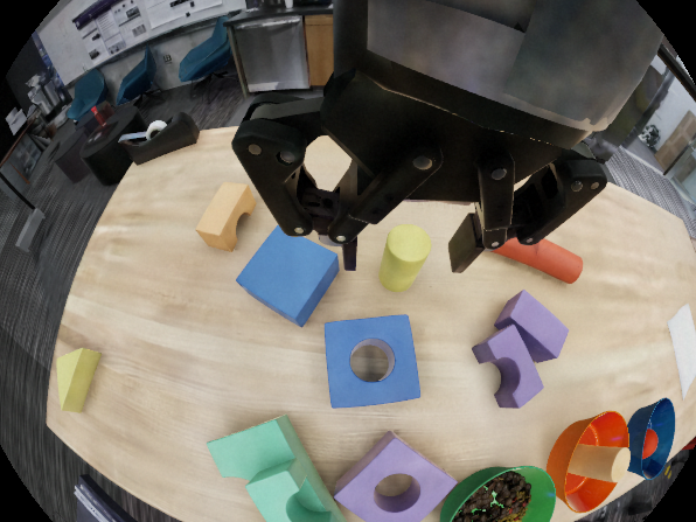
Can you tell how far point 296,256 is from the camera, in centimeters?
25.8 centimeters

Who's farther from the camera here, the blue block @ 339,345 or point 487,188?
The blue block @ 339,345

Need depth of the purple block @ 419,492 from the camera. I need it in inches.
6.3 inches

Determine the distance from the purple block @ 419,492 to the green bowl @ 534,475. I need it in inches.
4.8 inches

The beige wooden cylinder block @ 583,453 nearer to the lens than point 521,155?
No

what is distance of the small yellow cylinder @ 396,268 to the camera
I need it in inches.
9.1 inches

